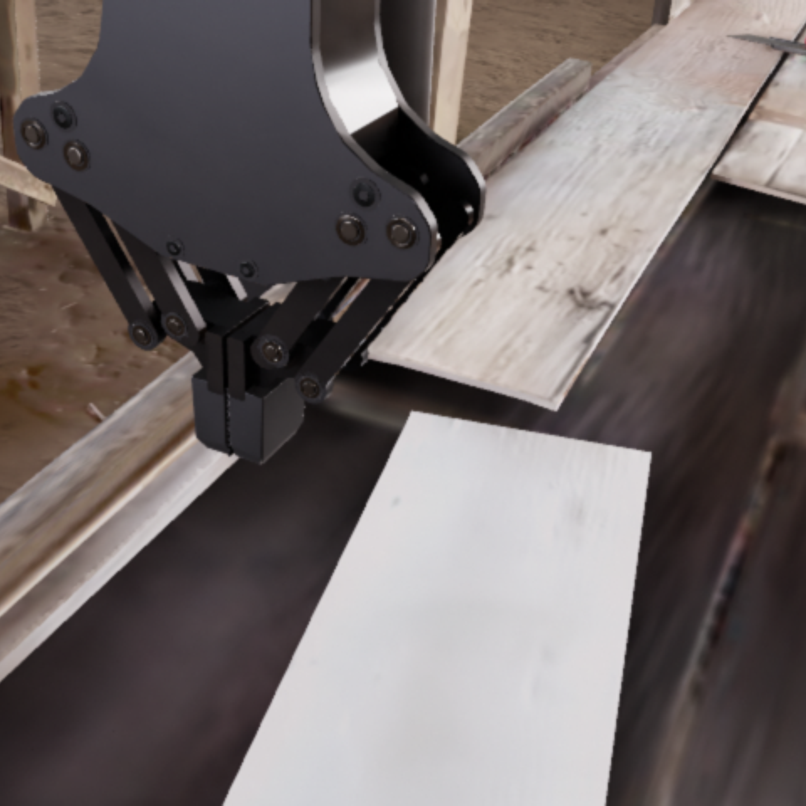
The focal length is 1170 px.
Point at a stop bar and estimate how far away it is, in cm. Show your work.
Location: (24, 536)
Edges: (35, 475), (88, 535)
Span in the image = √((88 − 35)² + (535 − 475)²) = 80 px
Real span ≈ 2.0 cm
Distance from the camera = focal length × real span ÷ span in the image = 1170 × 2.0 ÷ 80 = 29.2 cm
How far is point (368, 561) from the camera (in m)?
0.292
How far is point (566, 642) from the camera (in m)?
0.272
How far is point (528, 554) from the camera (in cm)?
29.9
